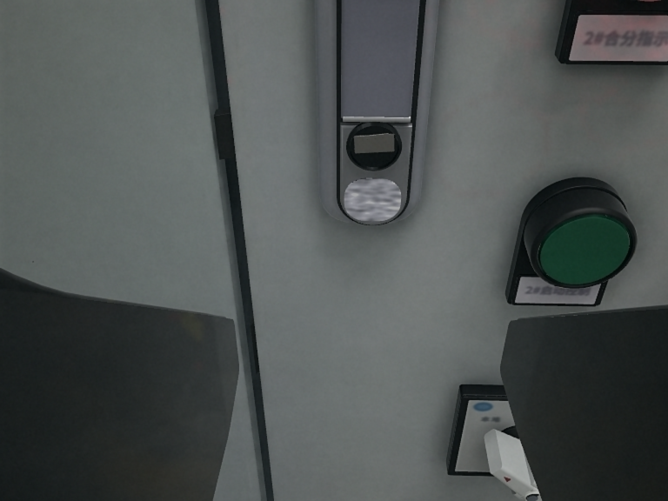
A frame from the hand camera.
Q1. what is distance of the surface at column 189, row 98 to the camera
(Unit: centimetres)
A1. Roughly 17.3 cm

Q2. what is distance of the surface at column 72, row 458 to the camera
(Unit: centimetres)
A2. Roughly 4.6 cm

Q3. what is distance of the surface at column 153, row 298 to the camera
(Unit: centimetres)
A3. Roughly 21.9 cm

Q4. what is distance of the surface at column 176, row 442 to the camera
(Unit: centimetres)
A4. Roughly 7.2 cm

Q5. what is distance of the surface at column 117, row 113 to the camera
(Unit: centimetres)
A5. Roughly 17.7 cm

Q6. what is distance of the surface at column 59, row 225 to the camera
(Unit: centimetres)
A6. Roughly 20.1 cm

Q7. What is the distance between the camera and the surface at column 243, row 408 (centimetres)?
A7. Roughly 25.5 cm

Q8. How far from the surface at column 117, row 113 is the surface at column 243, row 408 (centimetres)?
A8. Roughly 12.8 cm

